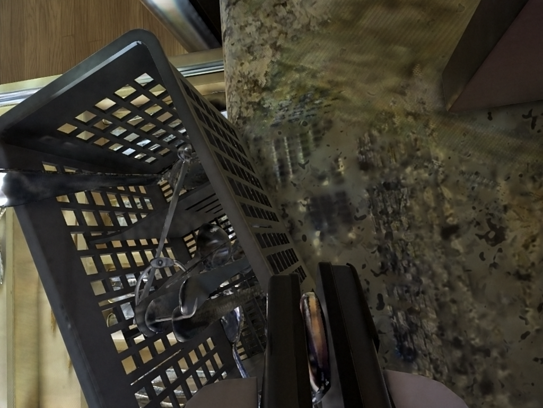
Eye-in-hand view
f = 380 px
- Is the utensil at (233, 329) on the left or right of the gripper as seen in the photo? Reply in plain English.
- The lateral correction needed for the utensil at (233, 329) is to the left.
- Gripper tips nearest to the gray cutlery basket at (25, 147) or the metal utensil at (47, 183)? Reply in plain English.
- Given the gray cutlery basket at (25, 147) and the metal utensil at (47, 183), the closer one to the gripper is the metal utensil.
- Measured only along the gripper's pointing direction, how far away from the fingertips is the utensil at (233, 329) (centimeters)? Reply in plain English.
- Moving straight along its axis, the tool tip reaches the level of the utensil at (233, 329) after 14.1 cm.
